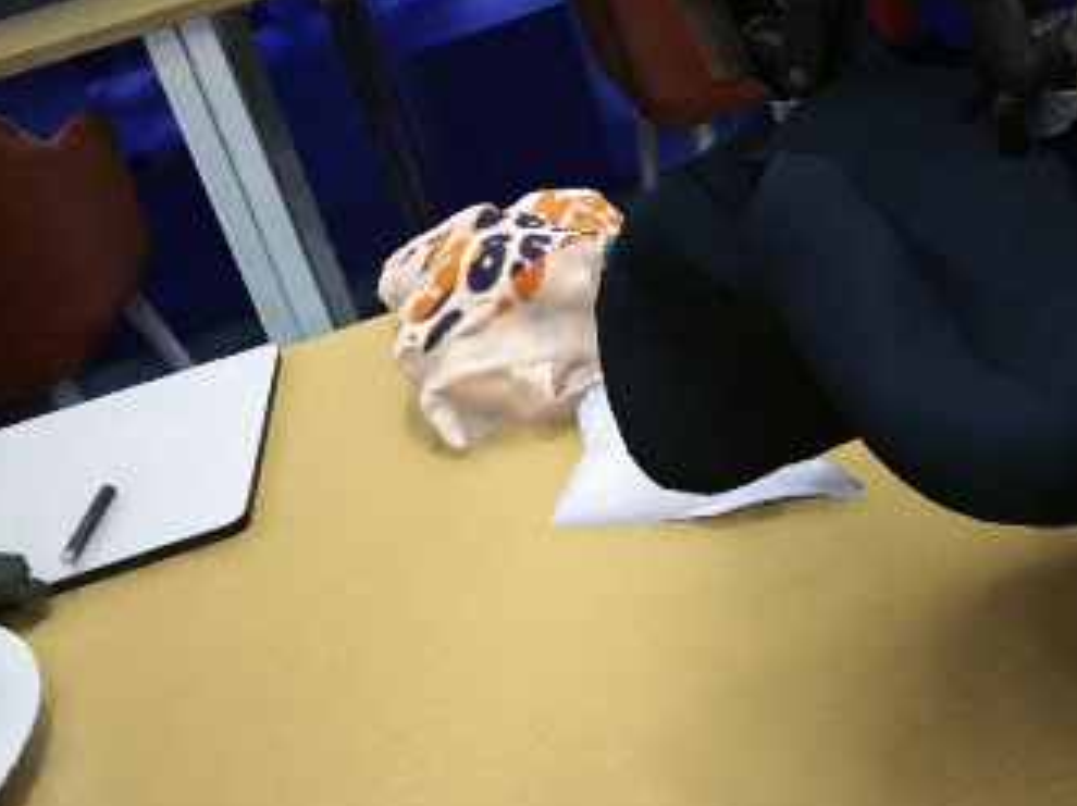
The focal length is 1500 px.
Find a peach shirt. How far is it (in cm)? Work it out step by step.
Position in the image: (497, 285)
Opposite edges: (489, 205), (538, 427)
Size in pixels = √((538 - 489)² + (427 - 205)²) = 227 px
Real size ≈ 10.6 cm
Distance from the camera = focal length · real size / size in pixels = 1500 · 10.6 / 227 = 70.0 cm
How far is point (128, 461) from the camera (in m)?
0.747
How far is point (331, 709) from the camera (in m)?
0.530
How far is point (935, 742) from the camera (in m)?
0.439
